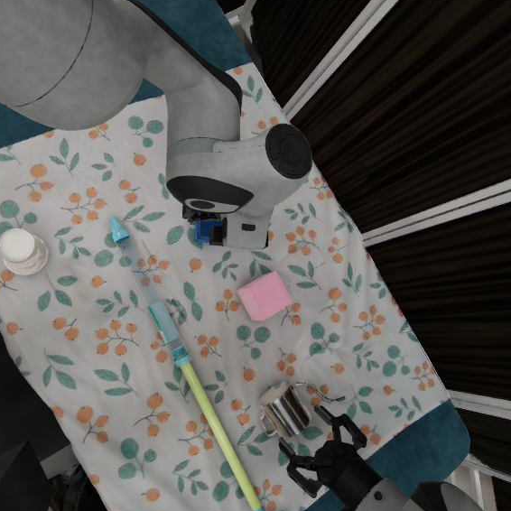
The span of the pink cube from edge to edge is 9.2 cm.
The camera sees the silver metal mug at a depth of 74.4 cm.
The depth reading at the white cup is 65.9 cm.
